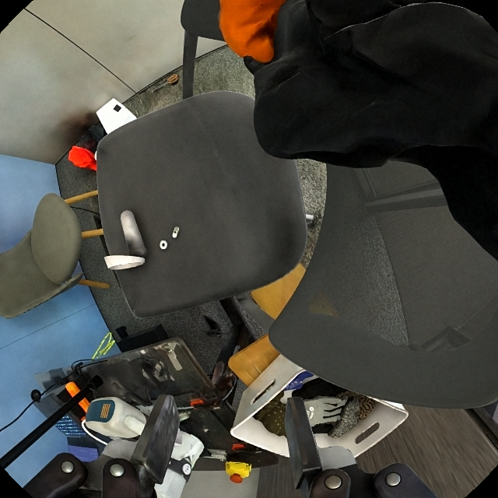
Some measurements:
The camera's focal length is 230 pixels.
gripper has to go left to reach point [268, 248]? True or false?

false

how far to point [313, 47] from gripper tips in each direction
(Unit: m)

right 0.040 m, up 0.171 m and forward 0.026 m

quick check: point [182, 268] left or right of the tool tip

left

What distance along the pointing axis separates the jaws from point [182, 268]? (Unit: m)

approximately 0.387 m

From where this photo was taken, how far away is point [268, 248]? (Unit: m)

approximately 0.453 m

